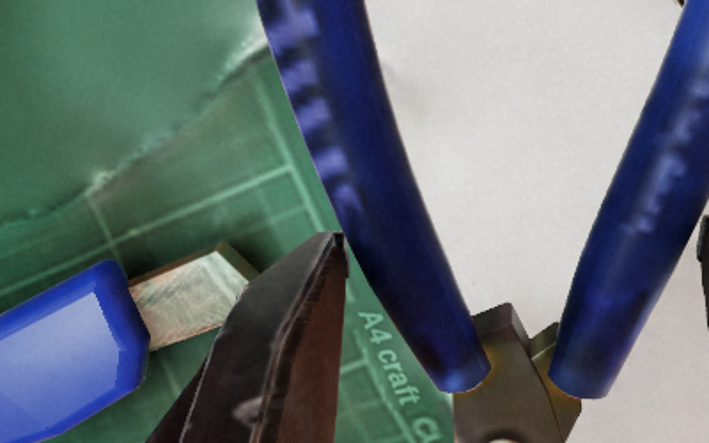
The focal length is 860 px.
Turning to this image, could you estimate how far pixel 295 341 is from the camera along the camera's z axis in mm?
82

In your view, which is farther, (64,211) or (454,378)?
(64,211)

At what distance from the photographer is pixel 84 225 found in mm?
224

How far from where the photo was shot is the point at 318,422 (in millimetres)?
91

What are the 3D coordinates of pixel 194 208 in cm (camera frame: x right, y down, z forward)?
(-3.8, -0.4, 21.6)

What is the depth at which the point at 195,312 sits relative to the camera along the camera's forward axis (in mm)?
210

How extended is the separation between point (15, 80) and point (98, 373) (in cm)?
7.4

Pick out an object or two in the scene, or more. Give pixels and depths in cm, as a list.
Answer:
- blue side cutters [704, 98]: 8.6 cm

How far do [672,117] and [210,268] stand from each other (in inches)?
5.34

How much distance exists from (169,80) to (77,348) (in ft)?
0.213

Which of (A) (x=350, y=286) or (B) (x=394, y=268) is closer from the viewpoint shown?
(B) (x=394, y=268)

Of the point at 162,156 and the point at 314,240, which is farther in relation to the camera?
the point at 162,156

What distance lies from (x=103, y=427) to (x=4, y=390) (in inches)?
1.07

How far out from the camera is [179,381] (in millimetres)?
225

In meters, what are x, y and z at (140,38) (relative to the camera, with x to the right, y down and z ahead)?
(-0.050, -0.044, 0.212)

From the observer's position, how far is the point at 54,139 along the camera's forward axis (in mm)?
222

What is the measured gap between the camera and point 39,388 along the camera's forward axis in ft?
0.705

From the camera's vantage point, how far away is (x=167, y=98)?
213 mm
